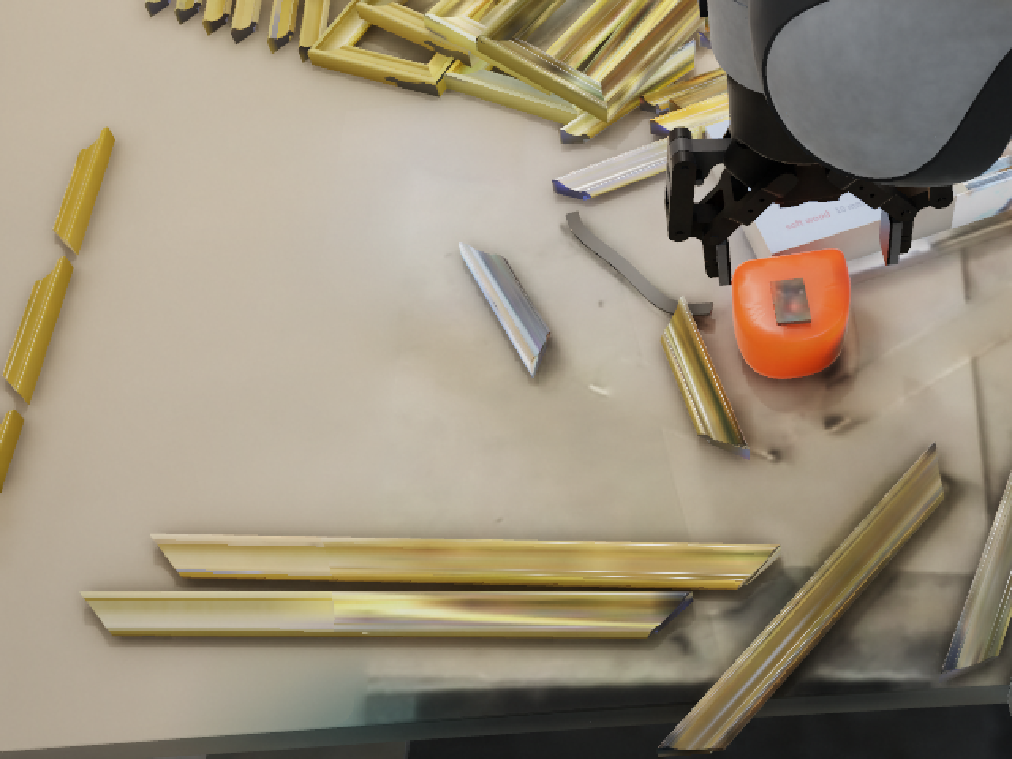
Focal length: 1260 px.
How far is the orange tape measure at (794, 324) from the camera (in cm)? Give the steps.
Real size ≈ 7.4 cm
Opposite edges: (784, 254), (802, 375)
Size in pixels = sqrt((802 - 784)^2 + (375 - 254)^2) = 122 px
Distance from the camera = focal length * real size / size in pixels = 1260 * 7.4 / 122 = 76.4 cm
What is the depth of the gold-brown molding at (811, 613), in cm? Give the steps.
Real size ≈ 2.4 cm
Opposite edges: (793, 597), (829, 629)
Size in pixels = sqrt((829 - 793)^2 + (629 - 597)^2) = 48 px
Distance from the camera = focal length * real size / size in pixels = 1260 * 2.4 / 48 = 63.0 cm
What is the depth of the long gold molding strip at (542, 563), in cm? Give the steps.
Real size ≈ 33.6 cm
Opposite edges: (167, 557), (768, 567)
Size in pixels = sqrt((768 - 167)^2 + (567 - 557)^2) = 601 px
Distance from the camera = focal length * real size / size in pixels = 1260 * 33.6 / 601 = 70.4 cm
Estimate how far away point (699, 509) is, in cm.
70.2
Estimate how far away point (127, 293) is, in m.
0.845
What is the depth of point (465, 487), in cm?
72.7
